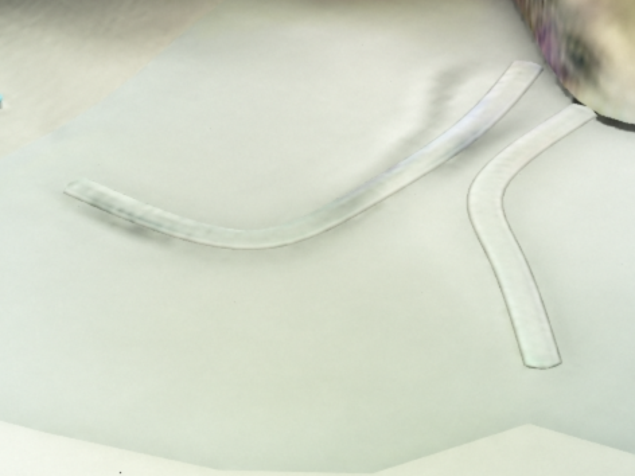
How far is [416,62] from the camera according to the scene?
978mm

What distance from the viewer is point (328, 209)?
914mm

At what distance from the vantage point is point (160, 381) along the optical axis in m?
0.86

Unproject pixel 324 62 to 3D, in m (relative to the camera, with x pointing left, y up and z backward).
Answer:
(-0.002, 0.043, -0.978)

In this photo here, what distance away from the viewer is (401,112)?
3.141ft

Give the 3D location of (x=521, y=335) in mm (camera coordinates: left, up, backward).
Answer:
(-44, -21, -870)

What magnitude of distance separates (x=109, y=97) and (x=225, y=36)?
0.131ft

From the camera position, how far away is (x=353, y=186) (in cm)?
92.9

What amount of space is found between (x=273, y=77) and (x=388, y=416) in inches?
5.80

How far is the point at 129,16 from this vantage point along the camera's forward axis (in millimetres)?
998

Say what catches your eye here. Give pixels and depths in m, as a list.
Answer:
- white cloth strip [524, 313]: 0.877 m
- thin white cloth strips [471, 123]: 0.946 m

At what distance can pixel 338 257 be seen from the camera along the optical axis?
0.90 metres

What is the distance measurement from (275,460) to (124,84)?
0.16 m

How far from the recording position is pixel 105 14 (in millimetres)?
1000

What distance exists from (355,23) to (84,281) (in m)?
0.13
